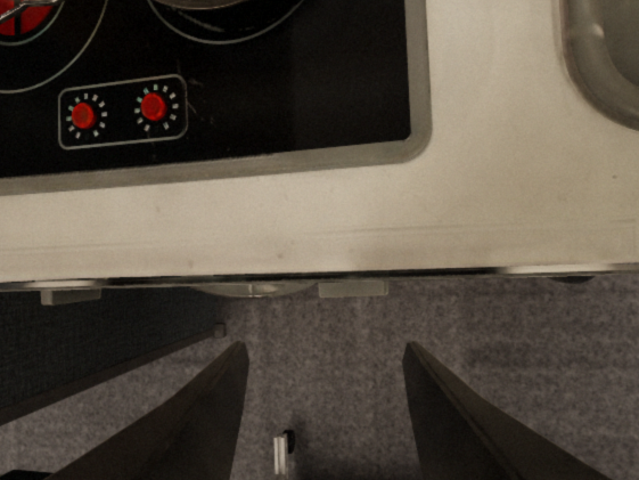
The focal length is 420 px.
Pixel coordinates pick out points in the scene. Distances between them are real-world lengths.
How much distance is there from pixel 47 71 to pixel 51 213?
69mm

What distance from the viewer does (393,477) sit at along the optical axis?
791 mm

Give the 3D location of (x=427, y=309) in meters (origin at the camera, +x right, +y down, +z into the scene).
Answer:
(0.203, 0.130, 0.786)

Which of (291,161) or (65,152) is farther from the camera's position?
(65,152)

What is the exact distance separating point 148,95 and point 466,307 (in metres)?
0.703

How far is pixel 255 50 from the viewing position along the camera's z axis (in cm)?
18.3

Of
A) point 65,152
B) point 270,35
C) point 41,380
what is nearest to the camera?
point 270,35

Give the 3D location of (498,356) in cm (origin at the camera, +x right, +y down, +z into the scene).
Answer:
(32.4, 21.0, 75.8)

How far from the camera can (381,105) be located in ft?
0.560

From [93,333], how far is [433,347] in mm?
562

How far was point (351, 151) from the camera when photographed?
173 millimetres

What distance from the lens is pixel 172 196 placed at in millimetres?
194

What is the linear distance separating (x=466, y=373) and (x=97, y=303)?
62.1 cm

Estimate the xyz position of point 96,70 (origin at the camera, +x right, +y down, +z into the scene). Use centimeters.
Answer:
(-10.6, -8.1, 20.0)

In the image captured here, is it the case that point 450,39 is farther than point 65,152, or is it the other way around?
point 65,152

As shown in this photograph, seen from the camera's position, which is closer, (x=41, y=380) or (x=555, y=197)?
(x=555, y=197)

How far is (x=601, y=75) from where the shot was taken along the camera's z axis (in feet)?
0.501

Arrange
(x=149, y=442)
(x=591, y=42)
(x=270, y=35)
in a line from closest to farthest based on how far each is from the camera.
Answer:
(x=149, y=442) → (x=591, y=42) → (x=270, y=35)

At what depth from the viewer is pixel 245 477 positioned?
2.797ft

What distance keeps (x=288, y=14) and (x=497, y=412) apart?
6.76 inches

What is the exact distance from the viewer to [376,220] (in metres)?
0.174

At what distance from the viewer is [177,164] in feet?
0.621

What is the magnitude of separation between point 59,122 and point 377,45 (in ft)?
0.505
